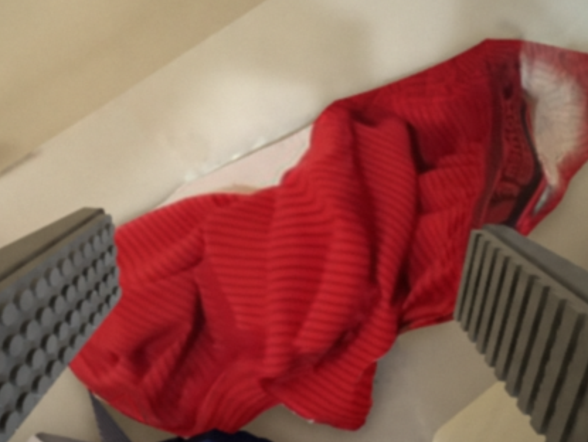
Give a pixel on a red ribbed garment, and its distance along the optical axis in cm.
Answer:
(216, 289), 20.7 cm

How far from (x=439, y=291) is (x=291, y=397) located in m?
0.088

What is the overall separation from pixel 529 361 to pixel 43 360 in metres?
0.079

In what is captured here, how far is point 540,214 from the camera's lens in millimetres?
234

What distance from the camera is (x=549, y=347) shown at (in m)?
0.065

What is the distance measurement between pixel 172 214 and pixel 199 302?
0.052m

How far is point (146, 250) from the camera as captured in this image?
216 mm

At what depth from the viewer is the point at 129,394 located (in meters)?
0.204

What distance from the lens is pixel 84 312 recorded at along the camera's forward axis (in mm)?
77

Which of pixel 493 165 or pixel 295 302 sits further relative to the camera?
pixel 493 165

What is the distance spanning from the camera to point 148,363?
20.8 cm

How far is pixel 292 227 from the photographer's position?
0.699 ft

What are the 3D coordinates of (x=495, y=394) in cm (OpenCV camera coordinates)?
(9.9, 8.7, 20.9)

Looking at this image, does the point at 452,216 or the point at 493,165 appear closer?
the point at 452,216

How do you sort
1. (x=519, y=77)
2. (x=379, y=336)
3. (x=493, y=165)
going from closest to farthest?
(x=379, y=336) → (x=493, y=165) → (x=519, y=77)

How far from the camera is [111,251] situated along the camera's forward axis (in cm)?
8.9

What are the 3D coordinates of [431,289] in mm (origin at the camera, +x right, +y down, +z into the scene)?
(63, 33, 197)

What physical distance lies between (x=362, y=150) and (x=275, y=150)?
49 mm
